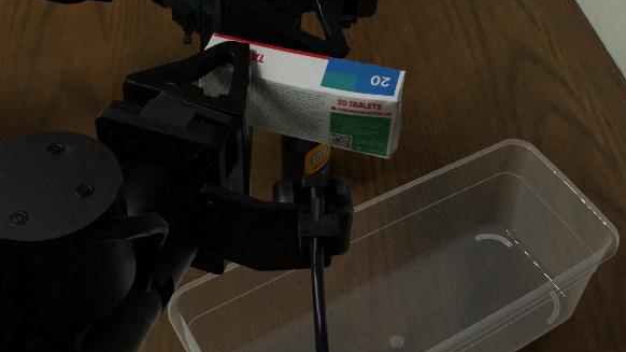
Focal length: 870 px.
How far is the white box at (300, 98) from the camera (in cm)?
53.6
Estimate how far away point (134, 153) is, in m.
0.435
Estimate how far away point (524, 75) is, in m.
0.937
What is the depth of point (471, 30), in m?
0.985
